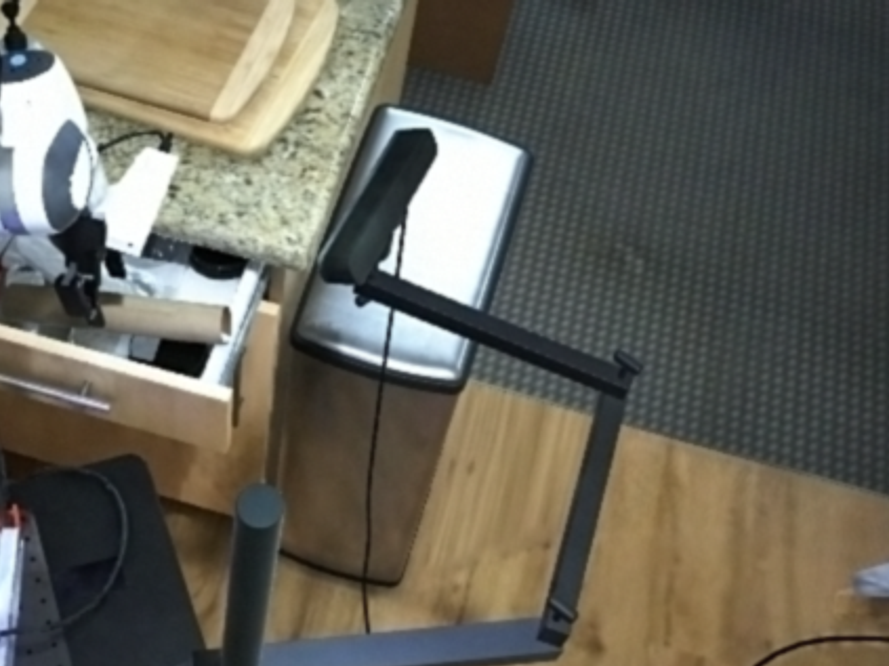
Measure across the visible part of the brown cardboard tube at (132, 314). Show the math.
True size ≈ 27.9 cm
Endpoints: (2, 300), (230, 325)
Size in pixels = sqrt((230 - 2)^2 + (325 - 300)^2) = 229 px
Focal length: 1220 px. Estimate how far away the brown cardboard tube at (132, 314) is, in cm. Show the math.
Depth = focal length * true size / size in pixels = 1220 * 27.9 / 229 = 148.6 cm
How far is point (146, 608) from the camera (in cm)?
129.5
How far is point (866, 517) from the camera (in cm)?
227.2
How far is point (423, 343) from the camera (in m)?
1.626
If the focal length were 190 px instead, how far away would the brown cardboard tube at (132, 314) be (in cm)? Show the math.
Depth = focal length * true size / size in pixels = 190 * 27.9 / 229 = 23.1 cm
